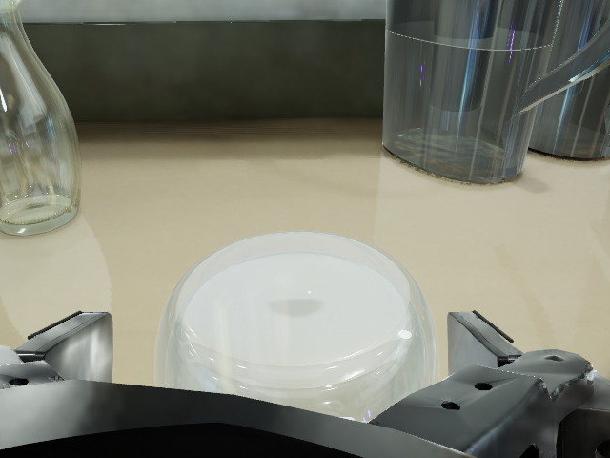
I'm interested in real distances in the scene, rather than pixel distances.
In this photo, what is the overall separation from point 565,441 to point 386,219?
33.1cm

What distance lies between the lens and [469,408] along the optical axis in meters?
0.064

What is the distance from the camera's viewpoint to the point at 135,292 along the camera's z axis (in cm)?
33.6

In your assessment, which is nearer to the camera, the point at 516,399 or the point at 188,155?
the point at 516,399

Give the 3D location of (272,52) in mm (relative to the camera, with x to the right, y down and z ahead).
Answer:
(-37, -196, 604)

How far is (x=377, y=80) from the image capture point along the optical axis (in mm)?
618

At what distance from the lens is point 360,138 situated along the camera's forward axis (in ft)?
1.880

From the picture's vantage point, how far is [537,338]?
0.965ft

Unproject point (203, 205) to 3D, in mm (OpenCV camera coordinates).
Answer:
(-82, -19, 439)

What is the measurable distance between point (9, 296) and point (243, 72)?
372 millimetres

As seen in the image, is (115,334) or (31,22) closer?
(115,334)

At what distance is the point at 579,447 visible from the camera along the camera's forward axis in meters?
0.086

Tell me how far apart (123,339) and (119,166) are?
258 mm

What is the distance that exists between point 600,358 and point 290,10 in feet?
1.554

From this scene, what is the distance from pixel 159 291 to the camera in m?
0.336

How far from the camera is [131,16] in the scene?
23.65 inches

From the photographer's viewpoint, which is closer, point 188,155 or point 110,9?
point 188,155

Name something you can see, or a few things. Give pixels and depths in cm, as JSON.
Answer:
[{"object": "water pitcher", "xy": [485, 49], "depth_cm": 41.0}, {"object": "clear glass bottle", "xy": [29, 165], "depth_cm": 36.4}]
